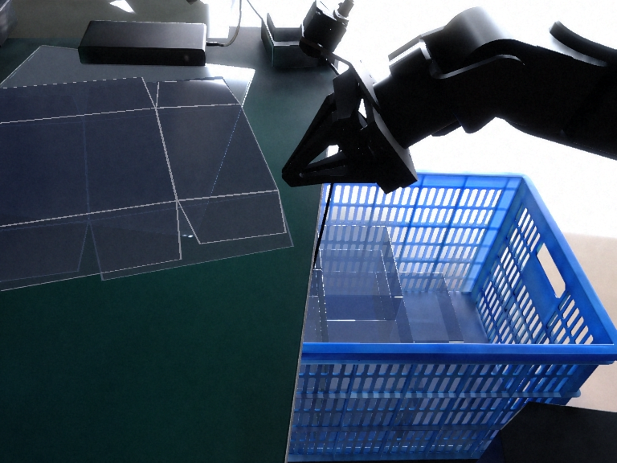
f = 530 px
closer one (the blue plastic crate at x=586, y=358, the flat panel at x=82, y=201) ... The flat panel
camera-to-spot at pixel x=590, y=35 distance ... 14.6 inches
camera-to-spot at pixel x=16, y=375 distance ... 14.1 inches
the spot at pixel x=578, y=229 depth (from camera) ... 65.2 inches
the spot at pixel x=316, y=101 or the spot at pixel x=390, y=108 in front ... The spot at pixel x=390, y=108
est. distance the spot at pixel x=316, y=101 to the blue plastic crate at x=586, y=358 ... 23.2 inches
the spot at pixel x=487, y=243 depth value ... 51.0 inches
